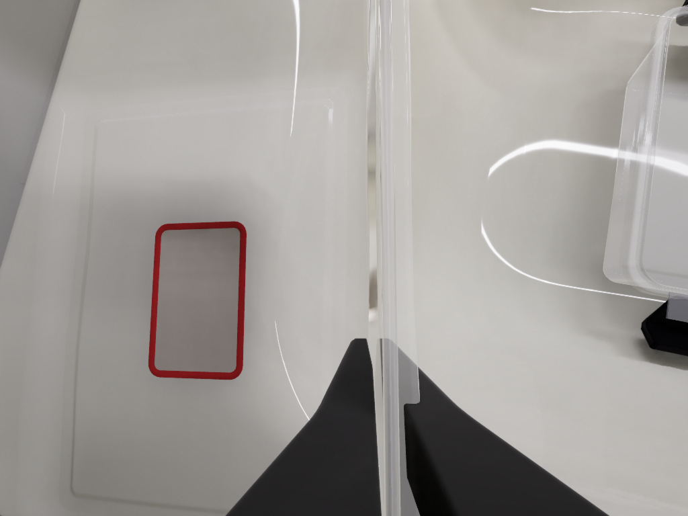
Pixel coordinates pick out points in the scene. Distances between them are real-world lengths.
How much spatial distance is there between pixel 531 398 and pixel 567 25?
25.4 cm

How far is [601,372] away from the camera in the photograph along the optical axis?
0.192 m

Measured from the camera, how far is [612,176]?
24.1 cm

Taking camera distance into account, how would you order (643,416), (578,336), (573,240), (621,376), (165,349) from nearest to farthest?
1. (165,349)
2. (643,416)
3. (621,376)
4. (578,336)
5. (573,240)

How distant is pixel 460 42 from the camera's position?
0.235m

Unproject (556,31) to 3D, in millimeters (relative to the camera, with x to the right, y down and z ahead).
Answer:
(149, -159, 256)

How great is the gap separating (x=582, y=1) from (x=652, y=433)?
0.273 metres

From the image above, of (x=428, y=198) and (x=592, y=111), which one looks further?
(x=592, y=111)

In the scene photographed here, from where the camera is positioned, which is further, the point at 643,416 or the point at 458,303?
the point at 458,303

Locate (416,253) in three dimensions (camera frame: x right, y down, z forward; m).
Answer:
(0.043, -0.003, 0.214)

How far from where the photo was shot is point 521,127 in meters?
0.251

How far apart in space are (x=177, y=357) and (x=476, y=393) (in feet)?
0.420

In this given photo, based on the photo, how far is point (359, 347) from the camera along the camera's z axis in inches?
2.87

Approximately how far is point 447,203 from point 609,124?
0.126 m

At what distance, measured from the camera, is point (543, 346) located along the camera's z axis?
0.673 feet

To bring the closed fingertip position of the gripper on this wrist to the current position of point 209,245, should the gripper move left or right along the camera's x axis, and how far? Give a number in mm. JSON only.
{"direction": "left", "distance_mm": 46}

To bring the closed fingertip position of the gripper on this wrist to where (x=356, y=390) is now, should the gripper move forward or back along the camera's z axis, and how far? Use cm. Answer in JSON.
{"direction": "back", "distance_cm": 3.1}

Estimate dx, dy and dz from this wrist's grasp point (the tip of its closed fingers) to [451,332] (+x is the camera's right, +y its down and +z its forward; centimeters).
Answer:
(5.2, 1.7, 11.5)

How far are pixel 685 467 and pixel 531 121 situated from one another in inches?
8.16

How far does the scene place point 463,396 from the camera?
162mm

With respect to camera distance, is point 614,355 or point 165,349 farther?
point 614,355

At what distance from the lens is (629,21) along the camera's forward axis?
25.0 centimetres

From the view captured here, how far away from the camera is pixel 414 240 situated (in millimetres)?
215

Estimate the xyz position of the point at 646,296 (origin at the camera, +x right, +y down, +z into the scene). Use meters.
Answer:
(0.188, 0.024, 0.227)

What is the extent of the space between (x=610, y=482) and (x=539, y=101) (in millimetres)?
229

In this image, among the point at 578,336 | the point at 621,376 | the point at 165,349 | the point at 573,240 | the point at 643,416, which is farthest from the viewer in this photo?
the point at 573,240

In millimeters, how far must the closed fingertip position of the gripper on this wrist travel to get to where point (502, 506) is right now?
54
